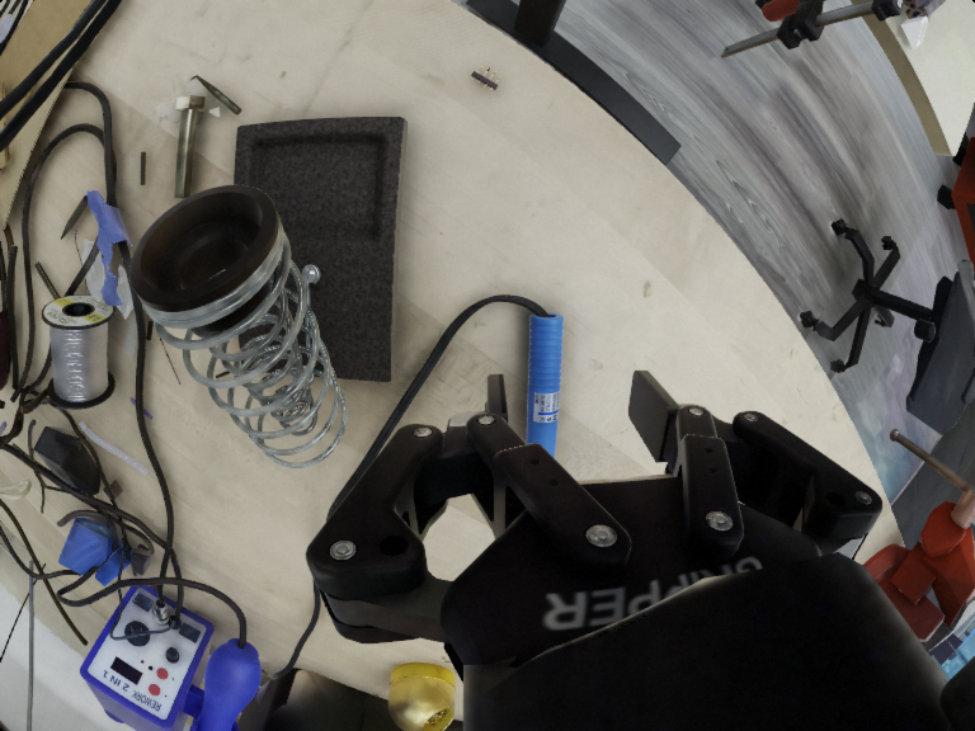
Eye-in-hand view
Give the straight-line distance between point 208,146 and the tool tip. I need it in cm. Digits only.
22.1
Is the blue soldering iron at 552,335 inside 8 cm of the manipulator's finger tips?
yes
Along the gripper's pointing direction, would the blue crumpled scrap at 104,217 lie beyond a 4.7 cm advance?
no
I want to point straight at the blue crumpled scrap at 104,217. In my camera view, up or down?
up
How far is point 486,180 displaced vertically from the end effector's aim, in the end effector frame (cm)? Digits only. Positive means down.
-8.6
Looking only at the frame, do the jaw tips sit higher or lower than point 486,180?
lower
